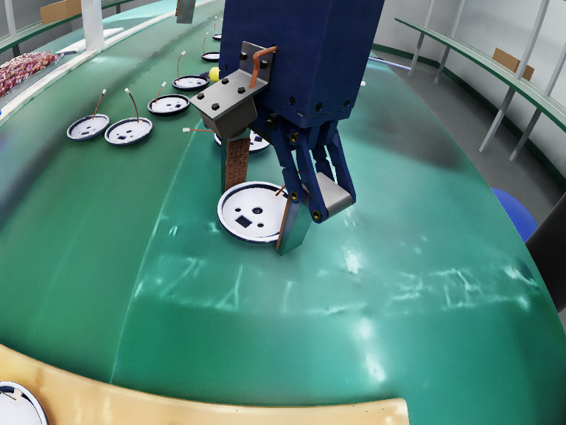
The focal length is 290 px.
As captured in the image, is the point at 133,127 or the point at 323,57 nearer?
the point at 323,57

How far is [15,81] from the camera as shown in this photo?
1.428 ft

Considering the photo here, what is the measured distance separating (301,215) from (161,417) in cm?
15.0

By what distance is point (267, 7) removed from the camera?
118 mm

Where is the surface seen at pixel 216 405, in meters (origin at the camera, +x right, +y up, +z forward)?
(-0.037, -0.107, 0.133)

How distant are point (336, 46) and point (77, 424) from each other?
242 mm

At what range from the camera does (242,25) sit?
0.446ft

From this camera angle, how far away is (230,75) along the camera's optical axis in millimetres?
147

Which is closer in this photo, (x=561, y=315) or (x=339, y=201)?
(x=339, y=201)

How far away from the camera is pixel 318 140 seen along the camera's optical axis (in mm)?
161

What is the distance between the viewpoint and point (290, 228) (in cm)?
18.8

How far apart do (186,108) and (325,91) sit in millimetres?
312

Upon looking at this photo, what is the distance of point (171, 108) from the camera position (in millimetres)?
380

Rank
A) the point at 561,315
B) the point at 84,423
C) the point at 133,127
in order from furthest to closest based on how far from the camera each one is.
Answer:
the point at 561,315 → the point at 133,127 → the point at 84,423

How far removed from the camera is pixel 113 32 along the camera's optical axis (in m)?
0.76

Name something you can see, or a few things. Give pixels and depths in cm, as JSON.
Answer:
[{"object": "wired disc", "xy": [91, 123], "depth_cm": 33.7}]

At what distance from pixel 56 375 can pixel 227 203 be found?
18.2 cm

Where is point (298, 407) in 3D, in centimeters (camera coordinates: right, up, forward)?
(0.9, -11.0, 13.8)
